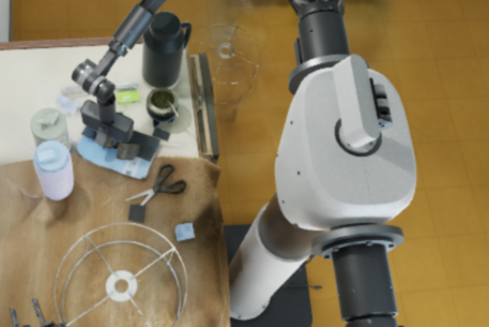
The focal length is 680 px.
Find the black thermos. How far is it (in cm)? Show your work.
Location: (154, 73)
Edge pixels: (142, 54), (182, 56)
Span in the image = √((182 − 142)² + (56 − 54)²) = 40 px
Real span ≈ 11.6 cm
Depth = focal length × real span / span in the image = 680 × 11.6 / 40 = 197.2 cm
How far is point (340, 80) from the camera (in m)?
1.145
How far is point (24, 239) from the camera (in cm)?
184.5
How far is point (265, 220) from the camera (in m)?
1.723
